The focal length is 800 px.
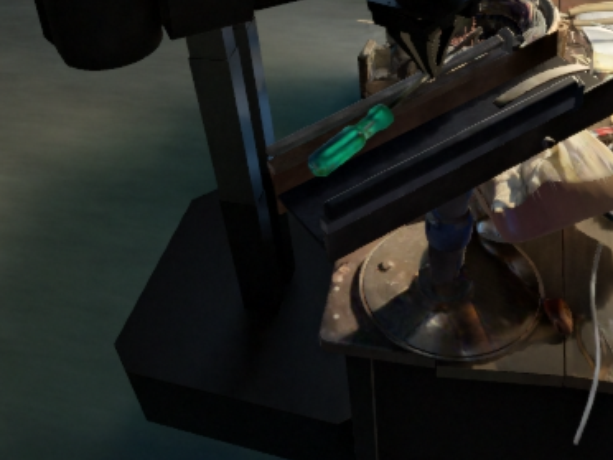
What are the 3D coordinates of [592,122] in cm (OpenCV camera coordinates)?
(33.4, -12.7, 98.9)

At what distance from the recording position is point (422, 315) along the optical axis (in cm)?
110.9

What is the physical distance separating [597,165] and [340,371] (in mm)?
798

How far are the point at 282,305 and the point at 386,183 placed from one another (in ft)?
3.416

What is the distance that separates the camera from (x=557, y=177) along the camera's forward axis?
1.074m

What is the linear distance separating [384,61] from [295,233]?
29.68 inches

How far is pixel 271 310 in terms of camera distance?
182.6 cm

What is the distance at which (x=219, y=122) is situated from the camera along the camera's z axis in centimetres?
144.0

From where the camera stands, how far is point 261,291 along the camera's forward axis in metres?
1.781

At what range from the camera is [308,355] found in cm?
175.1

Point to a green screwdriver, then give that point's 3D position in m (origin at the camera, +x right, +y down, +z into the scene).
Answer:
(327, 159), at (0.021, -0.073, 0.828)

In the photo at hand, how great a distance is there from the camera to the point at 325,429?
166.0 cm

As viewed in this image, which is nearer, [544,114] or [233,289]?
[544,114]

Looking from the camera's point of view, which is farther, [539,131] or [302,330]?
[302,330]

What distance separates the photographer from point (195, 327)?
182.6 cm

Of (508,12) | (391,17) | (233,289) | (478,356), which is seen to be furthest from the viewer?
(233,289)

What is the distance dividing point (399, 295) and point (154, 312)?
0.884 metres

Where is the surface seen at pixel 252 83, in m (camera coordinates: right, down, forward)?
(-0.099, -0.272, 1.475)
